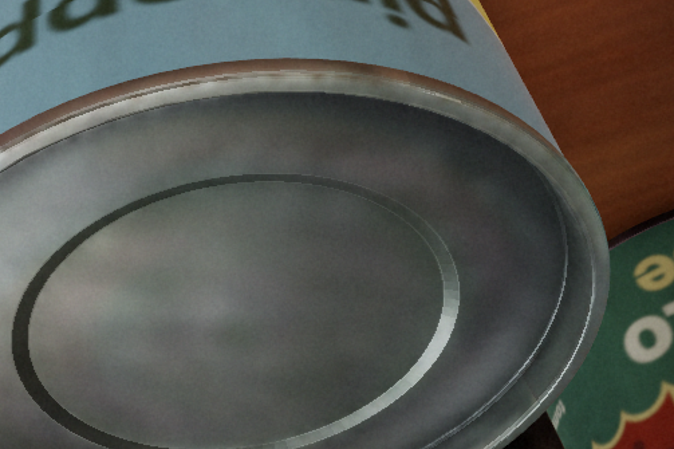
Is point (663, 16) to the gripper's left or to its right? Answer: right
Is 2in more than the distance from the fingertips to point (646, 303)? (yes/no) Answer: no
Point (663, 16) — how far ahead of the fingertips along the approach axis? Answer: 0.036m
